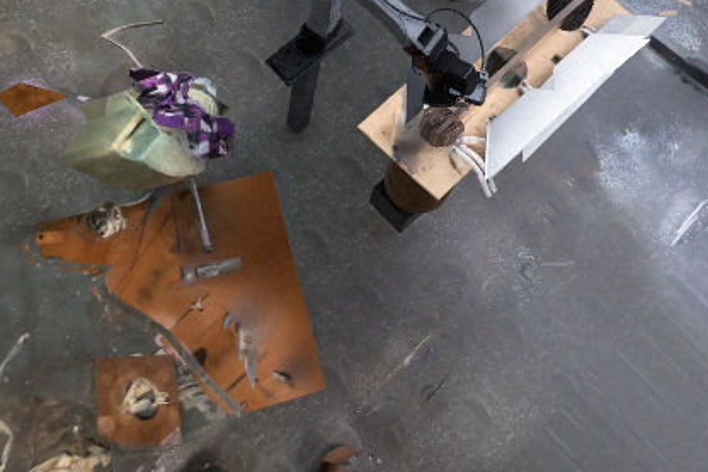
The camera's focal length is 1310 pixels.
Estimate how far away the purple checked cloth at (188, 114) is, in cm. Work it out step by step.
Physical size ≈ 30.7 cm
Endpoints: (145, 66), (225, 156)
Size in pixels = √((225 - 145)² + (156 - 66)²) = 120 px
Depth = focal length × physical size / size in pixels = 1310 × 30.7 / 120 = 335.1 cm
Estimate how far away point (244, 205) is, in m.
3.366
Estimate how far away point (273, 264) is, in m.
3.323
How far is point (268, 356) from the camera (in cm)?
323.6
